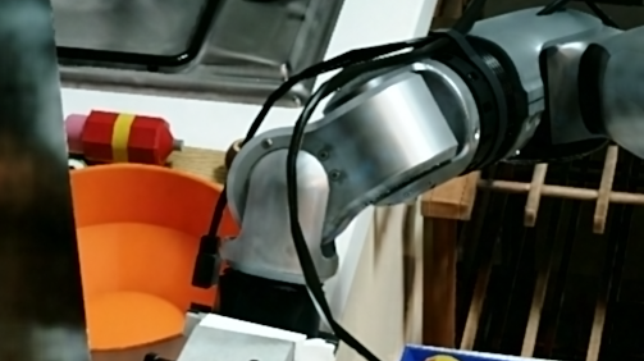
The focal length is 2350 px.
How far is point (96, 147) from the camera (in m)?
1.350
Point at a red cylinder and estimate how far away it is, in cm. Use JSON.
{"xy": [146, 131], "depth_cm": 134.0}
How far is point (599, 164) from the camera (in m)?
2.264
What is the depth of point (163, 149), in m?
1.344
